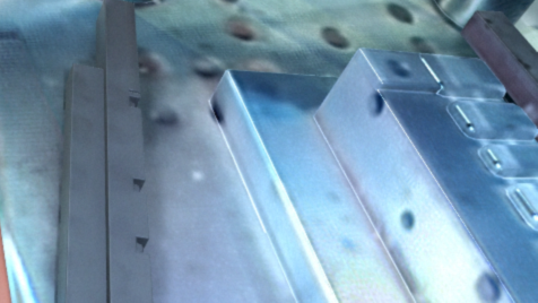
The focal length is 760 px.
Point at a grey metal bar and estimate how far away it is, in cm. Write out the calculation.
Location: (104, 121)
Edges: (63, 149), (143, 149)
Apparent size = 143 - 63 = 80 px
Physical size ≈ 2.4 cm
Distance = focal length * physical size / apparent size = 760 * 2.4 / 80 = 22.8 cm
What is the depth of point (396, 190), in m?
0.227
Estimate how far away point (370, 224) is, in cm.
23.6
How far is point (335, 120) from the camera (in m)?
0.255
